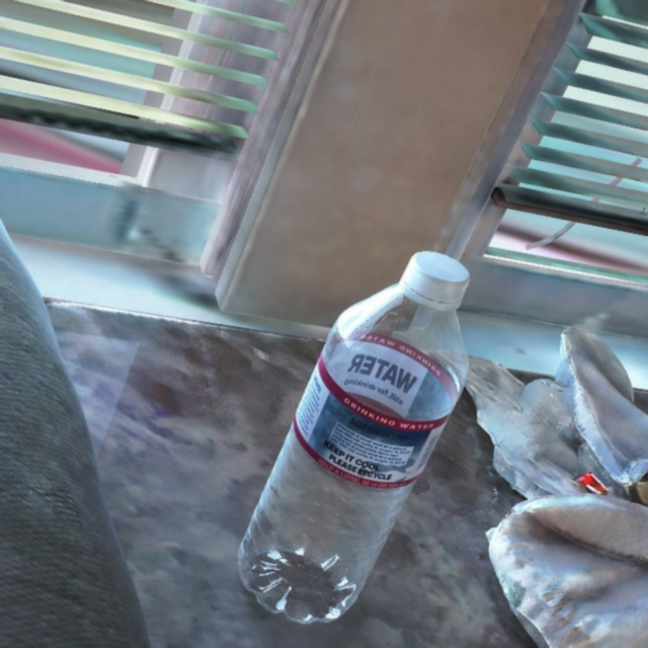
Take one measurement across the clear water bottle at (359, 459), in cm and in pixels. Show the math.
Actual span ≈ 6.2 cm
Endpoints: (290, 427), (413, 484)
Apparent span = √((413 − 290)² + (484 − 427)²) = 136 px
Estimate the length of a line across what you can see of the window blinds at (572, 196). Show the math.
Actual span ≈ 2.9 cm
Endpoints: (568, 220), (576, 178)
Apparent span = √((576 − 568)² + (220 − 178)²) = 43 px
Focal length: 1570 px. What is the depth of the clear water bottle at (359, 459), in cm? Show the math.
Depth = focal length × actual span / apparent span = 1570 × 6.2 / 136 = 71.6 cm
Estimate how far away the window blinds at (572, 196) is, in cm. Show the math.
Depth = focal length × actual span / apparent span = 1570 × 2.9 / 43 = 105.9 cm
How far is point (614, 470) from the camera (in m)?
0.898
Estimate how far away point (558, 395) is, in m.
0.934
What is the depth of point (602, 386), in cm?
94.5
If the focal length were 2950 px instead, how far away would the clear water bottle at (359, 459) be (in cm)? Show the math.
Depth = focal length × actual span / apparent span = 2950 × 6.2 / 136 = 134.5 cm
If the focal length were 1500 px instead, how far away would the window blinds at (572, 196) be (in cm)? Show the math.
Depth = focal length × actual span / apparent span = 1500 × 2.9 / 43 = 101.2 cm
